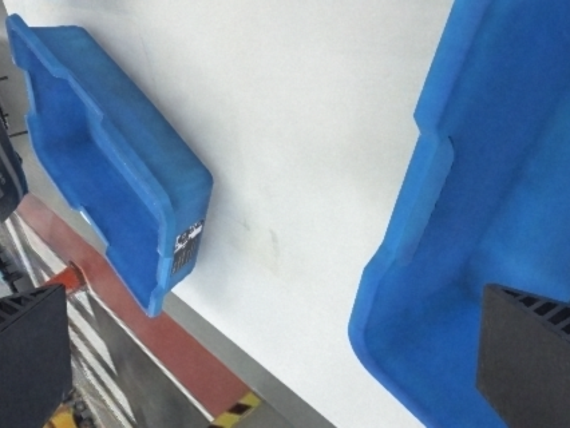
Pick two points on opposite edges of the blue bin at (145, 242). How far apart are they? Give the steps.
Real size ~ 33.6 cm
Opposite edges: (13, 13), (195, 267)
Size in pixels = sqrt((195 - 13)**2 + (267 - 13)**2) = 312 px
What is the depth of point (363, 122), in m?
0.318
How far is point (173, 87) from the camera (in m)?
0.485
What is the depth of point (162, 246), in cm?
46.8
